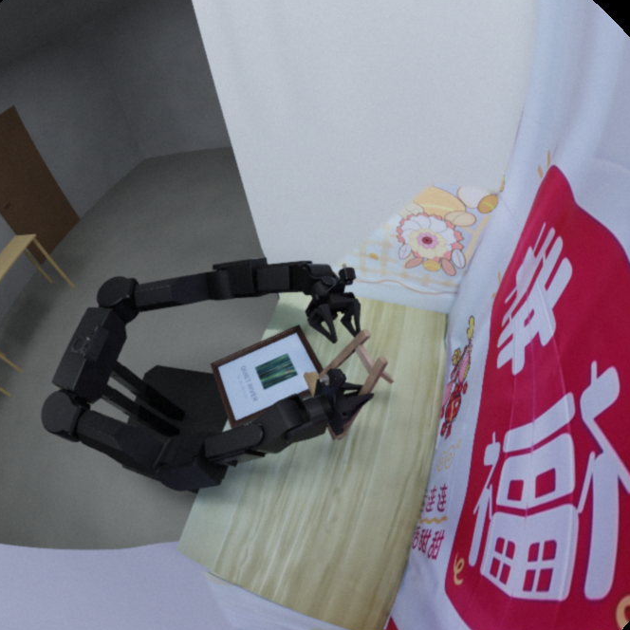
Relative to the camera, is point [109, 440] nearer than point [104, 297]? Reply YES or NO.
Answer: YES.
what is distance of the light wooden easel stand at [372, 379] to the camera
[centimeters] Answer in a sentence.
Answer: From the viewpoint of this photo, the light wooden easel stand at [372, 379] is 56.3 cm away.
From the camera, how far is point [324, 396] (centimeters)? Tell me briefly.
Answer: The depth of point [324, 396] is 55.1 cm.
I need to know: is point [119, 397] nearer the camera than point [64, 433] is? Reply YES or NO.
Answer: NO.
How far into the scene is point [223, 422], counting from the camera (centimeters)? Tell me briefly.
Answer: The photo places point [223, 422] at a depth of 131.8 cm.
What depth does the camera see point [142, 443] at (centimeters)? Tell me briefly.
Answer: The z-distance from the camera to point [142, 443] is 60.9 cm.
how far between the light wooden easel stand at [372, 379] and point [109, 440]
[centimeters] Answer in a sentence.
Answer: distance from the light wooden easel stand at [372, 379] to point [109, 440] is roughly 61.7 cm
